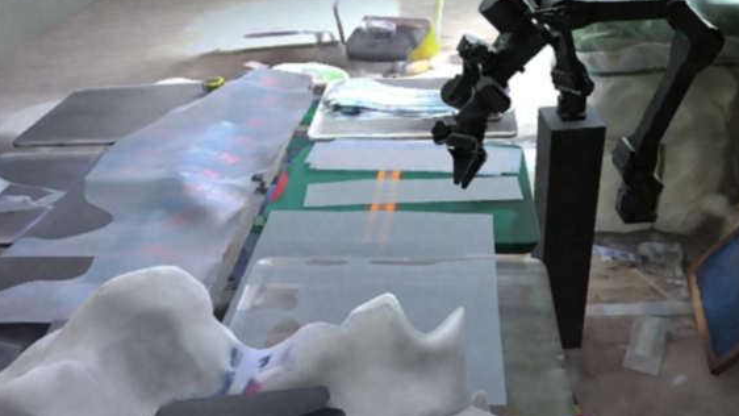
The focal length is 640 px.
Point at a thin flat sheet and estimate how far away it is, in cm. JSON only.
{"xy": [497, 186], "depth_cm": 143.2}
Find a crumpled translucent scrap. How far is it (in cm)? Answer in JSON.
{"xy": [652, 256], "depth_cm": 235.9}
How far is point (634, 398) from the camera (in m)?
1.86
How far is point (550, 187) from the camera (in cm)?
172.3
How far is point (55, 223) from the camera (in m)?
1.45
